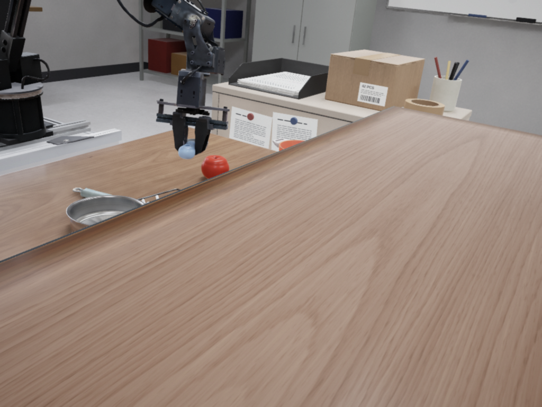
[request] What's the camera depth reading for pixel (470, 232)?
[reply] Estimated at 50.0 centimeters.
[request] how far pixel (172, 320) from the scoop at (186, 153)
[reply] Estimated: 37.2 centimeters.
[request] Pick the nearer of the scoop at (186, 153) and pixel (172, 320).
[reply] Pixel (172, 320), it seems.
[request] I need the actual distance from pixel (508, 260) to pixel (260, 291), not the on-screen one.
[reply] It comes to 23.6 centimeters.
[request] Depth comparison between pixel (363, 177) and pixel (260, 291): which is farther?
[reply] Pixel (363, 177) is farther.
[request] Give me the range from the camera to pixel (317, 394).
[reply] 28.1 centimeters, roughly.
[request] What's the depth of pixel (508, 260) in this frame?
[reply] Somewhere near 45.1 centimeters.
